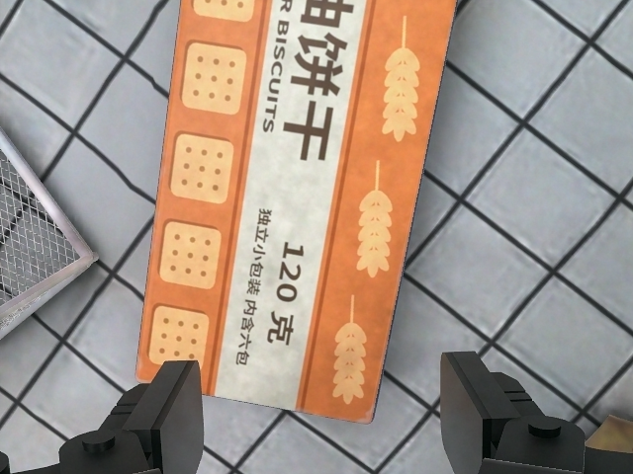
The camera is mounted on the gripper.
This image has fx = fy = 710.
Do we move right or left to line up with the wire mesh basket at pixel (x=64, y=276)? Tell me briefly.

Easy: left.

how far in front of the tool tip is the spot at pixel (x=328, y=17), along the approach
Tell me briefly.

Around 93 millimeters to go.

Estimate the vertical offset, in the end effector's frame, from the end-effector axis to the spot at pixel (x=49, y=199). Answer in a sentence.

The gripper should go 26 millimeters up.

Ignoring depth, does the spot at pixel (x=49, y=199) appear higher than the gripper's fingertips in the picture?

Yes.

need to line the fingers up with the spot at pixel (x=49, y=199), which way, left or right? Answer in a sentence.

The answer is left.

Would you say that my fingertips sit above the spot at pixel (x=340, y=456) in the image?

Yes.

